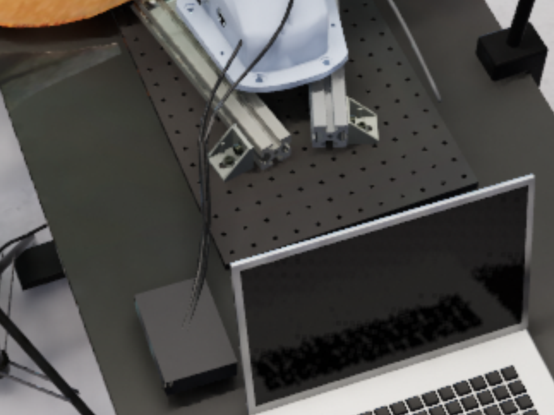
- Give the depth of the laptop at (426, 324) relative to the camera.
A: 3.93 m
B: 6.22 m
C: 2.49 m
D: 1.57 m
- D: 1.57 m
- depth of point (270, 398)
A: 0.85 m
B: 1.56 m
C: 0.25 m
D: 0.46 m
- B: 1.56 m
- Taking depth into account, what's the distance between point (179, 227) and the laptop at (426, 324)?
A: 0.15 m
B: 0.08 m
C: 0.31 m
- C: 0.31 m
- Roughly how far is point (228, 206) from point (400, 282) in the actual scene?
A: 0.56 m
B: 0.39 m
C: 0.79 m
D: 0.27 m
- D: 0.27 m
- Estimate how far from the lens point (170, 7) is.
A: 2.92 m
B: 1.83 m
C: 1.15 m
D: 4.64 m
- B: 1.83 m
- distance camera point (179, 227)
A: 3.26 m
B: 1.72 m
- B: 1.72 m
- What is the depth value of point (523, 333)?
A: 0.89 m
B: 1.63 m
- B: 1.63 m
